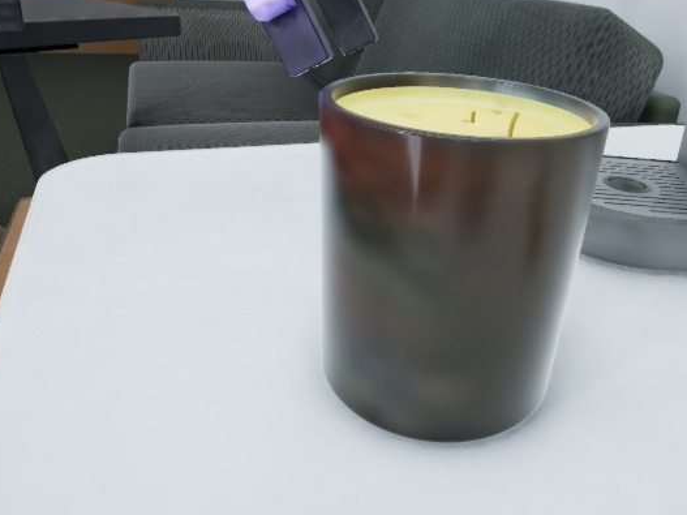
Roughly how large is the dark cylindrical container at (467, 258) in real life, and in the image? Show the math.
Real size ≈ 12.9 cm
Edge pixels: (464, 75), (464, 441)
Size in the image = 441 - 75 = 366 px
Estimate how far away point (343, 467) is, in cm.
17.5
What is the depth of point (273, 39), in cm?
26.3
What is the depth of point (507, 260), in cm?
16.0
